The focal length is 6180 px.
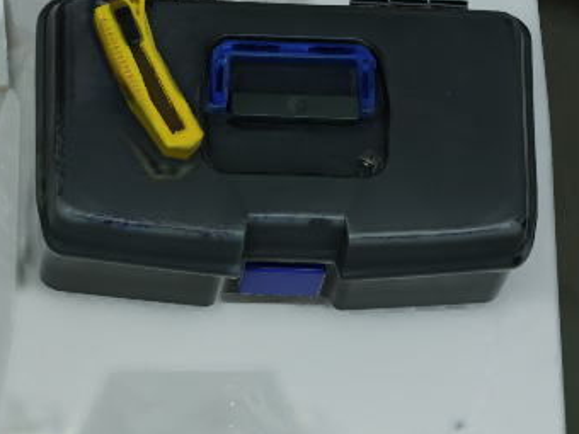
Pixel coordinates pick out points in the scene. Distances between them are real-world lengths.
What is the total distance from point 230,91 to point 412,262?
0.183 meters

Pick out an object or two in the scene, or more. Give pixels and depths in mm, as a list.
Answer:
- black toolbox (361, 232): 4438 mm

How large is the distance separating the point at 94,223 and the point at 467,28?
320mm

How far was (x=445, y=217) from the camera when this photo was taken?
14.605ft

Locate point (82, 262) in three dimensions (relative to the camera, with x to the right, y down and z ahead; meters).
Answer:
(-0.150, 0.033, 4.480)

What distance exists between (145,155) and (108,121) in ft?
0.122

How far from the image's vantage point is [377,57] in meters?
4.499

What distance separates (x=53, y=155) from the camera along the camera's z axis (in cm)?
444.0

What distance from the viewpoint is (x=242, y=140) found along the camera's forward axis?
4471 millimetres

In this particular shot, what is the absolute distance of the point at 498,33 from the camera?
451.8 cm

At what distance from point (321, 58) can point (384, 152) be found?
0.271 ft

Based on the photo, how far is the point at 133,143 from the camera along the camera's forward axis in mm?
4443

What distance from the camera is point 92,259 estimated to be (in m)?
4.443

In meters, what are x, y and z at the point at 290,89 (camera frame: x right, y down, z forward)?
(0.001, -0.093, 4.493)

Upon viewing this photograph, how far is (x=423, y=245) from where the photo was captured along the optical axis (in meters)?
4.451
